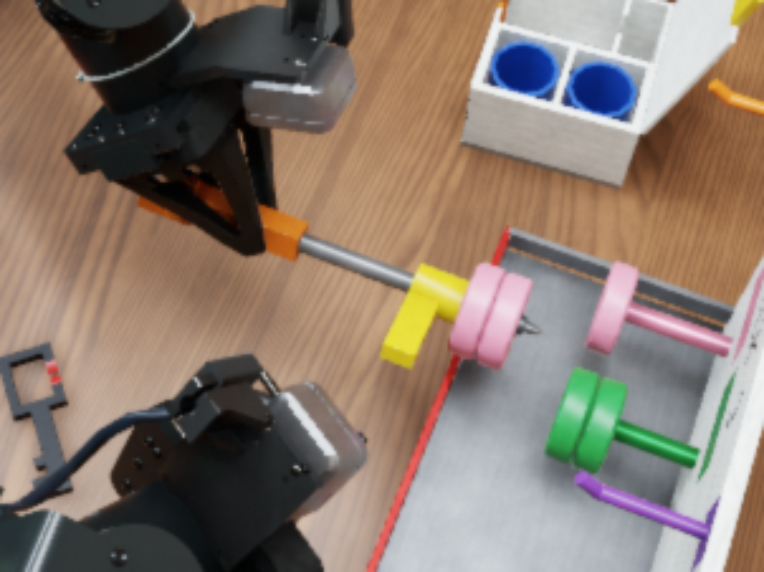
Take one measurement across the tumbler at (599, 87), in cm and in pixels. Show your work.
Real span ≈ 4.2 cm
Opposite edges: (569, 80), (634, 97)
Apparent span = √((634 − 569)² + (97 − 80)²) = 67 px
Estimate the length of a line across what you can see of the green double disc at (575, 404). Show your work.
Real span ≈ 4.6 cm
Opposite edges: (555, 460), (588, 369)
Apparent span = √((588 − 555)² + (460 − 369)²) = 97 px
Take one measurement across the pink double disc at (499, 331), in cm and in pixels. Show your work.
Real span ≈ 4.6 cm
Opposite edges: (487, 366), (520, 276)
Apparent span = √((520 − 487)² + (366 − 276)²) = 96 px
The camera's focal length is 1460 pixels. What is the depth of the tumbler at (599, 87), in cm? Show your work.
Depth = focal length × real span / apparent span = 1460 × 4.2 / 67 = 91.5 cm
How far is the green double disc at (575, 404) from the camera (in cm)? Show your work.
Depth = focal length × real span / apparent span = 1460 × 4.6 / 97 = 69.2 cm
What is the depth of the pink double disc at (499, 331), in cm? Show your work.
Depth = focal length × real span / apparent span = 1460 × 4.6 / 96 = 70.0 cm
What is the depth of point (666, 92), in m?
0.859
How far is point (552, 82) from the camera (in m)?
0.899
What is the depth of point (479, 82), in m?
0.894
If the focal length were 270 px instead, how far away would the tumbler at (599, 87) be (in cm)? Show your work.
Depth = focal length × real span / apparent span = 270 × 4.2 / 67 = 16.9 cm
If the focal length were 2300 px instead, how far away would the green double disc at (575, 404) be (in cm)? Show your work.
Depth = focal length × real span / apparent span = 2300 × 4.6 / 97 = 109.1 cm
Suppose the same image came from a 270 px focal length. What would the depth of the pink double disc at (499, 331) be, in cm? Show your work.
Depth = focal length × real span / apparent span = 270 × 4.6 / 96 = 12.9 cm
